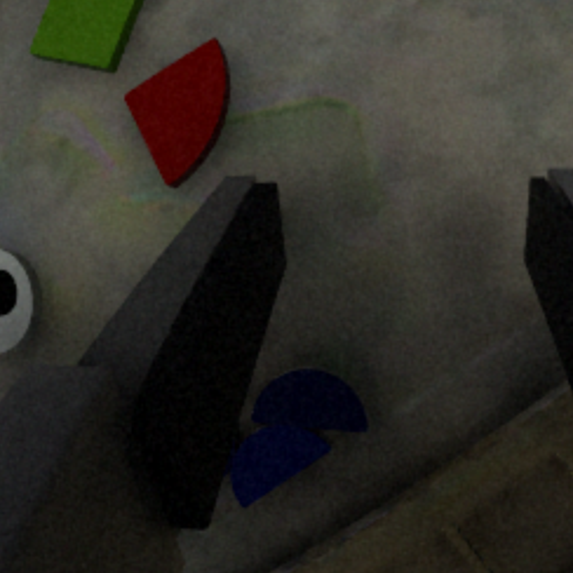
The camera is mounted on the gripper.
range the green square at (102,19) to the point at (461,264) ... 4.0 in
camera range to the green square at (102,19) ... 5.3 in
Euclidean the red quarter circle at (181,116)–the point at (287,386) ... 2.4 in
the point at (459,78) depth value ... 4.9 in
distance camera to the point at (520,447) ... 4.6 in
